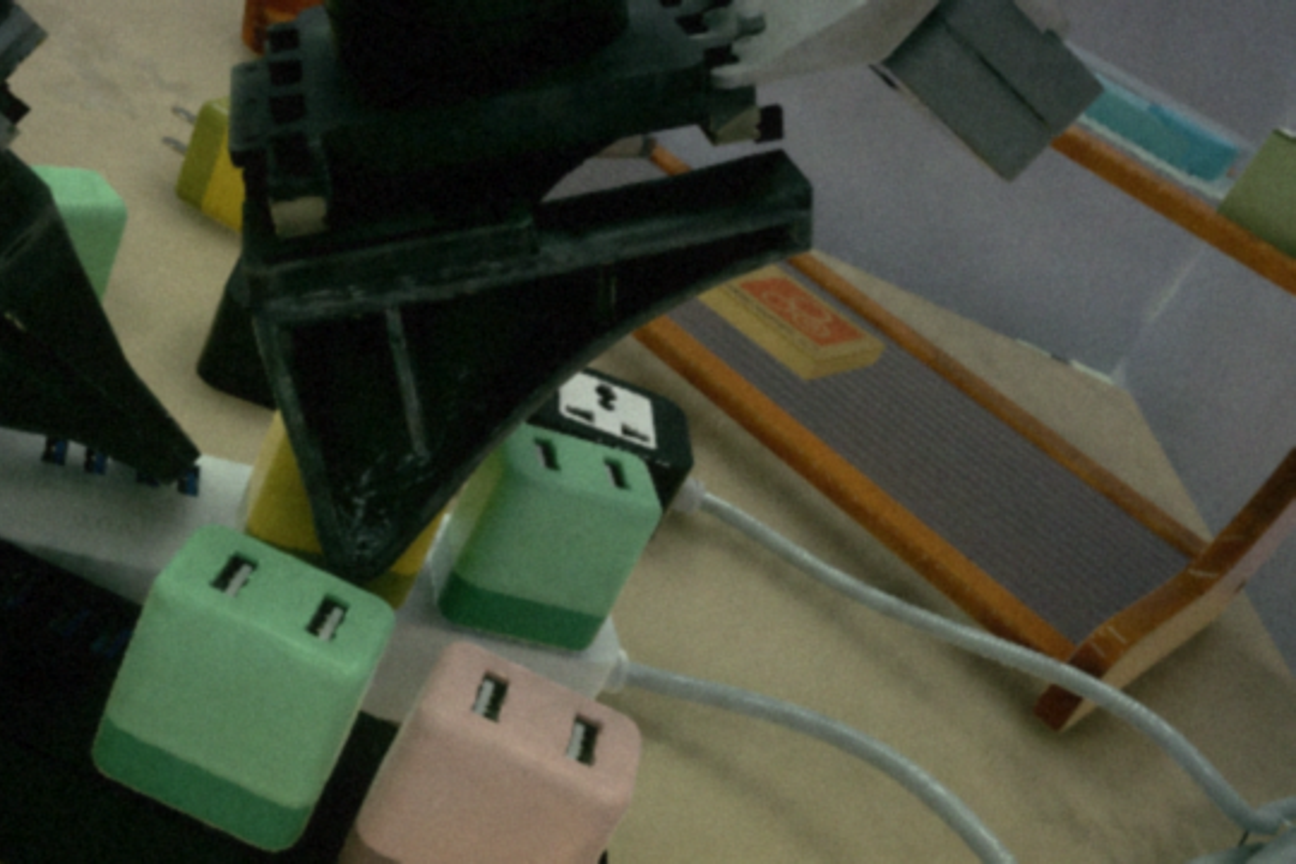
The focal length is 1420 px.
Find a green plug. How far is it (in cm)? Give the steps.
Location: (524, 512)
Edge pixels: (496, 633), (592, 442)
Size in pixels = √((592 − 496)² + (633 − 442)²) = 214 px
Actual size ≈ 5.1 cm
Depth = focal length × actual size ÷ size in pixels = 1420 × 5.1 ÷ 214 = 33.8 cm
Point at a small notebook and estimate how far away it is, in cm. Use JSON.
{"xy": [798, 325], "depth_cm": 59.6}
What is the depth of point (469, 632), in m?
0.34
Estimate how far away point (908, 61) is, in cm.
25.2
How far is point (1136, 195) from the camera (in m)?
0.47
